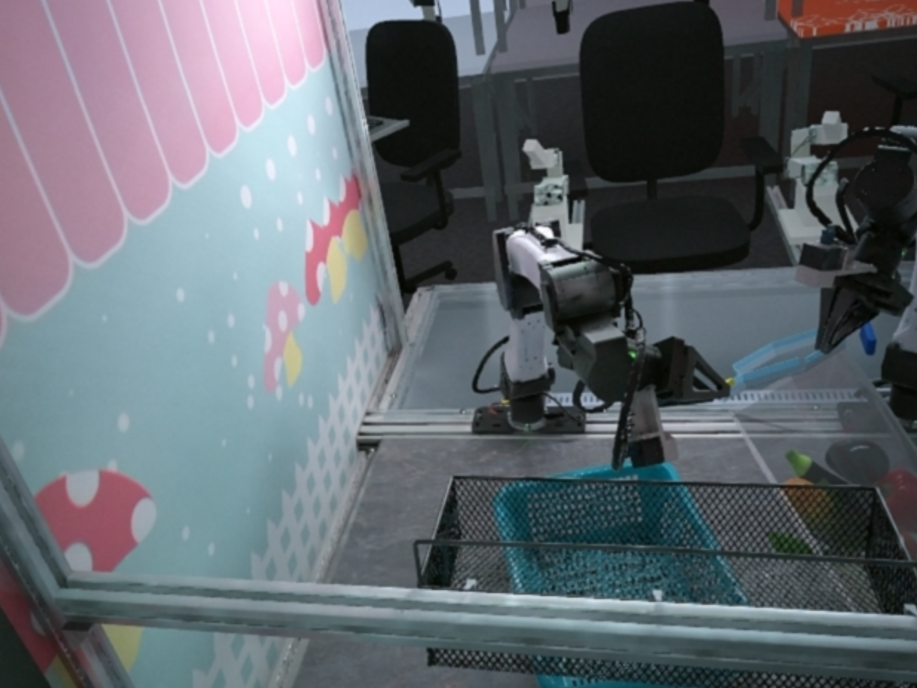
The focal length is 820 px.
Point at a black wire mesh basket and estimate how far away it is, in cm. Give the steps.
Position in the image: (448, 543)
Opposite edges: (434, 526), (909, 552)
Size in the image = √((909 − 434)² + (552 − 526)²) = 476 px
True size ≈ 37.6 cm
Depth = focal length × true size / size in the image = 820 × 37.6 / 476 = 64.8 cm
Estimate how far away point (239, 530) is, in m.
1.049
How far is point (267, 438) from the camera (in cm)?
113.6
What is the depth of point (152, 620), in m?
0.661
